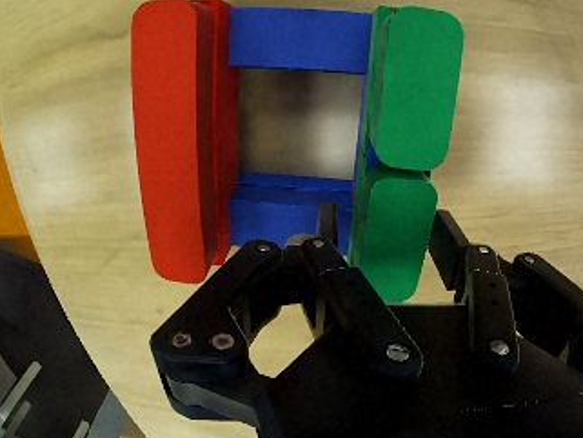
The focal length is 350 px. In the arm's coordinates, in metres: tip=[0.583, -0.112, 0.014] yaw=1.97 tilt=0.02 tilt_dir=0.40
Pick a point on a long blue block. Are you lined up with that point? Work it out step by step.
Long blue block: at (335, 33)
Spot straight below the gripper: (381, 215)
Gap right in the picture ≈ -0.031 m
Gap up in the picture ≈ 0.087 m
Picture right, in the arm's axes = (cos(yaw), sin(yaw)) = (cos(1.97), sin(1.97)) = (-0.389, 0.921)
Picture up, in the arm's axes = (-sin(yaw), cos(yaw)) = (-0.921, -0.389)
Move = gap right × picture right + gap up × picture up = -0.031 × (-0.389, 0.921) + 0.087 × (-0.921, -0.389) = (-0.068, -0.062) m
Goal = tip + move = (0.583, -0.112) + (-0.068, -0.062) = (0.515, -0.174) m
Distance to move = √((-0.068)² + (-0.062)²) = 0.092 m
Lined up (within 0.02 m)? 0.092 ≥ 0.02, so no
